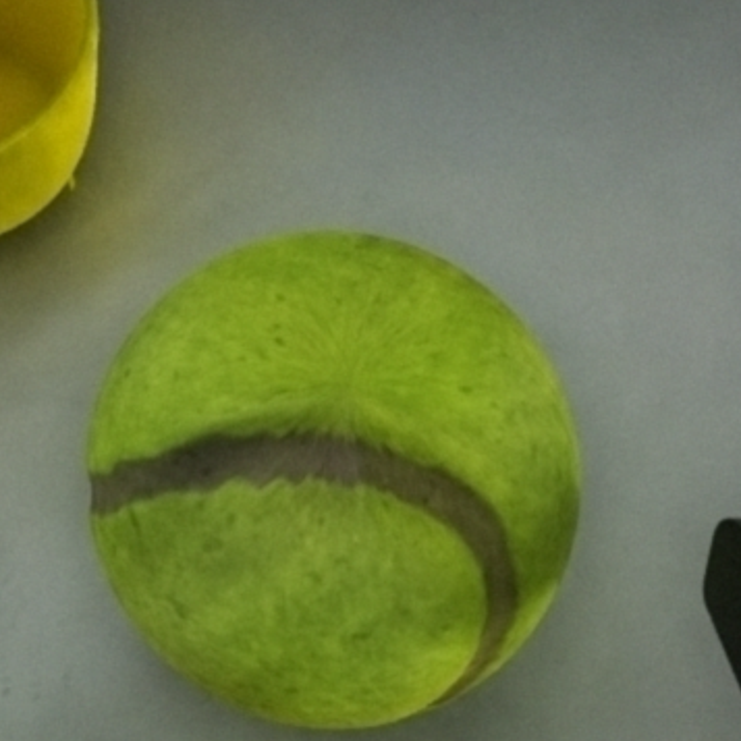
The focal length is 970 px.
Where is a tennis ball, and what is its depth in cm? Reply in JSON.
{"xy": [337, 428], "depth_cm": 9.7}
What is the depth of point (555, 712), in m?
0.15
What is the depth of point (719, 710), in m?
0.15
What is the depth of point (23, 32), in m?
0.18
